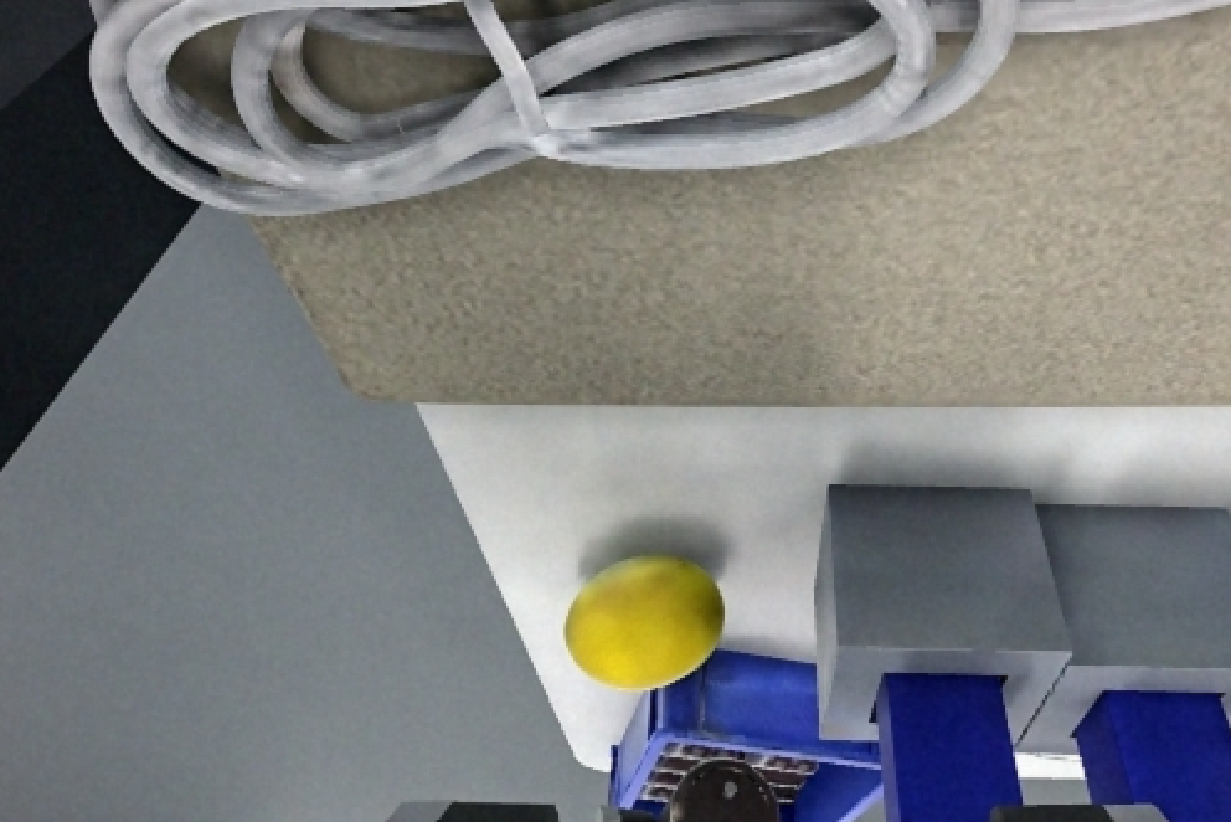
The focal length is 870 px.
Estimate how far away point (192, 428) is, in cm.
153.8
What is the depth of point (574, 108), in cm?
18.5
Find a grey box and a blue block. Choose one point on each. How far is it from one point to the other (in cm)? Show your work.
Grey box: pixel (907, 612), depth ≈ 34.1 cm
Blue block: pixel (949, 721), depth ≈ 33.5 cm
Difference across the image ≈ 4.3 cm
Depth difference = 34.1 − 33.5 = 0.6 cm
Distance = √(difference across the image² + depth difference²) = √(4.3² + 0.6²) = 4.3 cm
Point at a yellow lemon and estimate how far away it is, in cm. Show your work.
Position in the image: (644, 602)
Edge pixels: (573, 658), (716, 586)
Apparent size = √((716 − 573)² + (658 − 586)²) = 160 px
True size ≈ 7.6 cm
Distance = focal length × true size ÷ apparent size = 870 × 7.6 ÷ 160 = 41.3 cm
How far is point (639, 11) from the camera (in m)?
0.187
